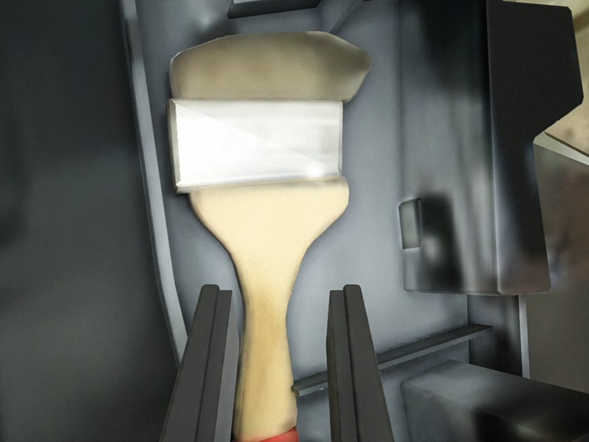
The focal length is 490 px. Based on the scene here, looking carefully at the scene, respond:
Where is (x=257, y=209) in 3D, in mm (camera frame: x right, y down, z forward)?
(-13, -4, 172)

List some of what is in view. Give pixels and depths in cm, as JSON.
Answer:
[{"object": "paint brush", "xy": [259, 101], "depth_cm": 17.1}]

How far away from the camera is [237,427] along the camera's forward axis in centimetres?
16.6

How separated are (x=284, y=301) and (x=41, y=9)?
133 millimetres

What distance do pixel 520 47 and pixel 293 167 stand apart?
0.08m

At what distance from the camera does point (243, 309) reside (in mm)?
177

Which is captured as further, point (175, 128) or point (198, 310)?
point (175, 128)

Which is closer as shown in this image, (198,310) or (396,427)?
(198,310)

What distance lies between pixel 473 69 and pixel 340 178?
5.8 cm

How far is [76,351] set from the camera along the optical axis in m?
0.16

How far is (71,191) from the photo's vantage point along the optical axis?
0.17m

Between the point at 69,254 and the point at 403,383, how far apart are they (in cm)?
13.2

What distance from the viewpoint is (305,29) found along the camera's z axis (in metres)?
0.20

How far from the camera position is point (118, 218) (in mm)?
171

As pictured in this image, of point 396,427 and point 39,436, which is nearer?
point 39,436

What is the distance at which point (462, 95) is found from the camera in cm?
16.7

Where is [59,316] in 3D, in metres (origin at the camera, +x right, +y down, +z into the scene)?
(-0.078, 0.032, 0.162)

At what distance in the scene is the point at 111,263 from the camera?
0.17 meters
